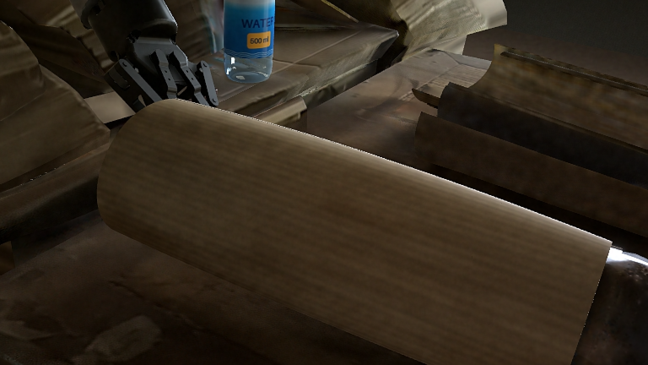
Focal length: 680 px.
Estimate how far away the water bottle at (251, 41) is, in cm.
85.7
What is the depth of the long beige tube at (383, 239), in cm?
50.6
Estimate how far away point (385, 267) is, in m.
0.466
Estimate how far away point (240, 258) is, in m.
0.515
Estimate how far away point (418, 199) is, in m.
0.484
